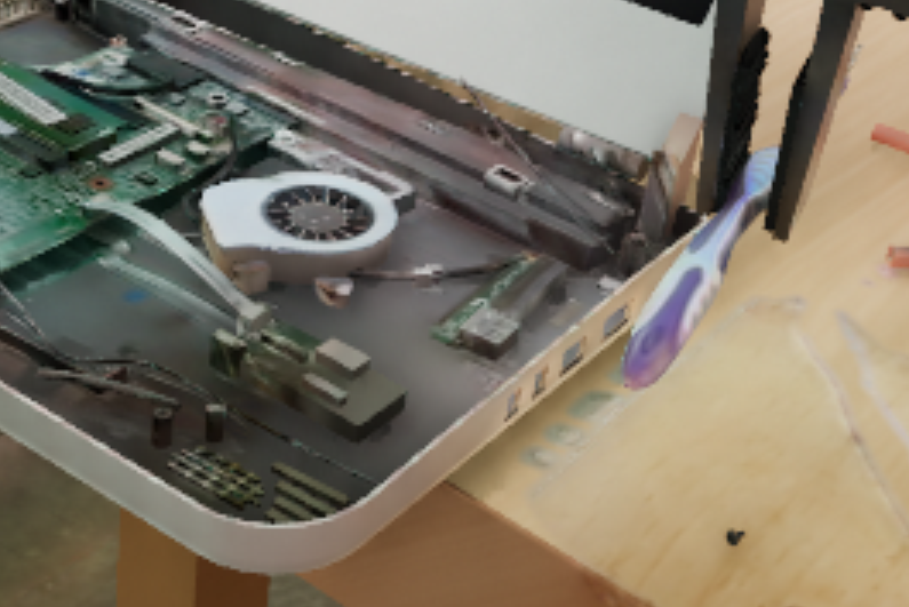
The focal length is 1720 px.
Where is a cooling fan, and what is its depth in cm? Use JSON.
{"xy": [276, 241], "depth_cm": 50.9}
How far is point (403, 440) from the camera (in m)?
0.463
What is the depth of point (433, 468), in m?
0.440
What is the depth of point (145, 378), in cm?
46.4
